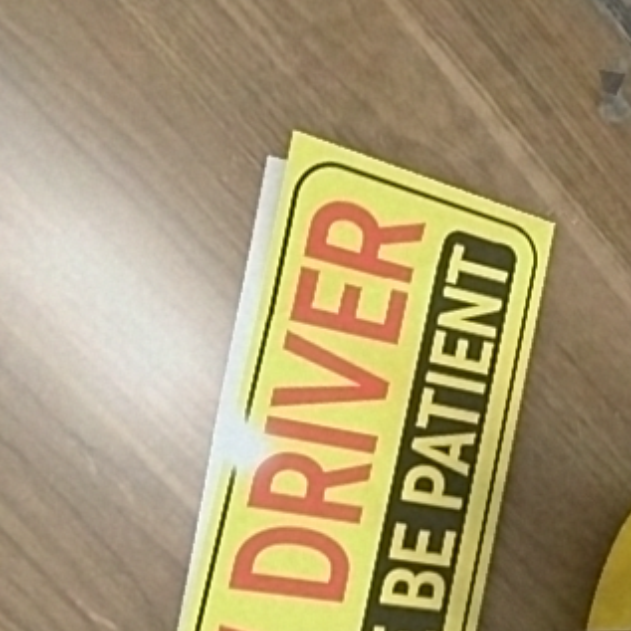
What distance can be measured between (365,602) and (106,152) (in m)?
0.178

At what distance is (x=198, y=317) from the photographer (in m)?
0.188

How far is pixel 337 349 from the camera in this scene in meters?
0.178

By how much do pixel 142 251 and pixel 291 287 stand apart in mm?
51

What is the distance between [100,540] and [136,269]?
9.1 centimetres

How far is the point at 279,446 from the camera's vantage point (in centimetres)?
17.4

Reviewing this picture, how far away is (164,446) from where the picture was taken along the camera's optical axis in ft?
0.593

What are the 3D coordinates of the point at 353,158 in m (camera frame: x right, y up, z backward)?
(0.018, 0.049, -0.176)

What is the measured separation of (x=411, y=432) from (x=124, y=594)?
0.356 ft

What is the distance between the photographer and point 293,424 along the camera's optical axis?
174mm

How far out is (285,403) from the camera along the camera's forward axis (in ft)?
0.578

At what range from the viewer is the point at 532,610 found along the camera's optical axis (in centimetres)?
15.8

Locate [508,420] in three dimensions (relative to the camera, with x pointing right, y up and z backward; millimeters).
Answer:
(75, -42, -168)

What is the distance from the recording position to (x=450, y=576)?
0.160 m
